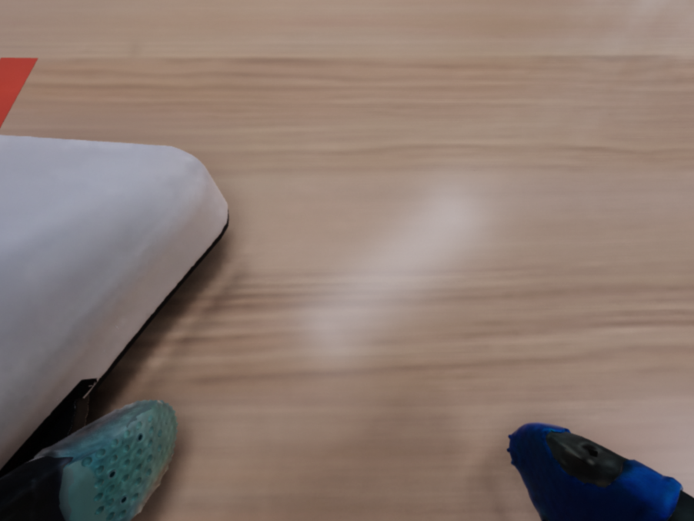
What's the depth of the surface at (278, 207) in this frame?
14.1 centimeters
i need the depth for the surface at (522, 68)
18.4 centimeters
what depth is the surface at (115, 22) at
18.7 centimeters
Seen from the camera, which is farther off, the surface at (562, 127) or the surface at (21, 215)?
the surface at (562, 127)
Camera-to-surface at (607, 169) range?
15.7 centimeters
